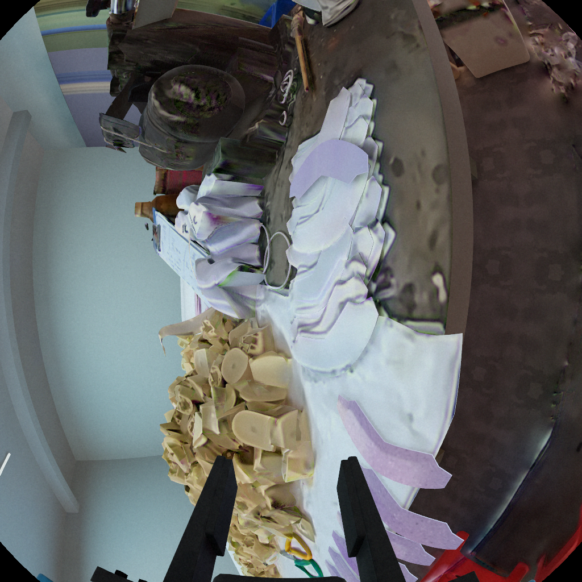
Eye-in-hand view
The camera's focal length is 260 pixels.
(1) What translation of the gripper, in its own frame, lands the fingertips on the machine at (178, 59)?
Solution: Left 14.8 centimeters, up 36.5 centimeters and forward 20.0 centimeters.
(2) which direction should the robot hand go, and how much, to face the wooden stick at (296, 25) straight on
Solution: Right 0.9 centimeters and up 40.0 centimeters.
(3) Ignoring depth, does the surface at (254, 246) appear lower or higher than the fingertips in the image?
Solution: Higher.
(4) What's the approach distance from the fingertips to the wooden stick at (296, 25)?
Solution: 18.8 centimeters.
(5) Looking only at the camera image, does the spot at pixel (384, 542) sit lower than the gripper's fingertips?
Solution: Yes.
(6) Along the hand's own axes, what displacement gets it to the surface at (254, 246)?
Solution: Left 4.3 centimeters, up 9.9 centimeters and forward 24.8 centimeters.
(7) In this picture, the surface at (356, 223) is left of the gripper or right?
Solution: Right.
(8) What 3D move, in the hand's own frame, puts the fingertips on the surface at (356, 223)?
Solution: Right 4.9 centimeters, up 11.8 centimeters and forward 10.3 centimeters.
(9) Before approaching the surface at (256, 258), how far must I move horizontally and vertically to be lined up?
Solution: Left 4.1 centimeters and up 8.4 centimeters.
